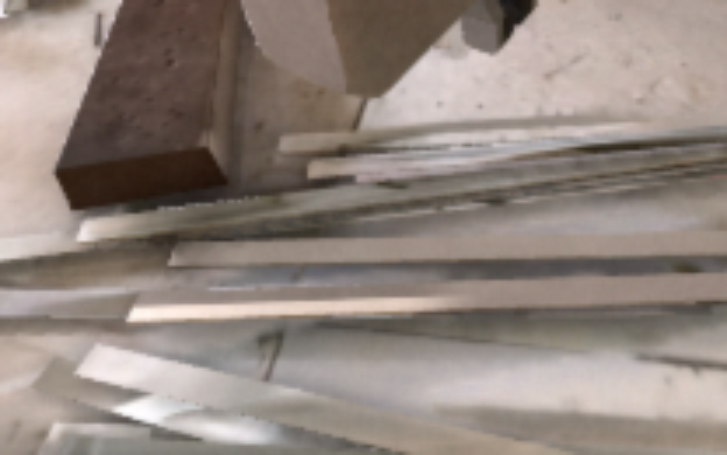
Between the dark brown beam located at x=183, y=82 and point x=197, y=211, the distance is 3 inches.
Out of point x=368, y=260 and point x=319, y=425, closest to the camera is point x=319, y=425.
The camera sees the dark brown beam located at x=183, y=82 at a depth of 12 inches.
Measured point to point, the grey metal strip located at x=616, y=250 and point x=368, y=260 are 4 inches apart.
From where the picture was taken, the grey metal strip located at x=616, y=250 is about 9 inches away.
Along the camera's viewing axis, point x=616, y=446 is 8 inches out.
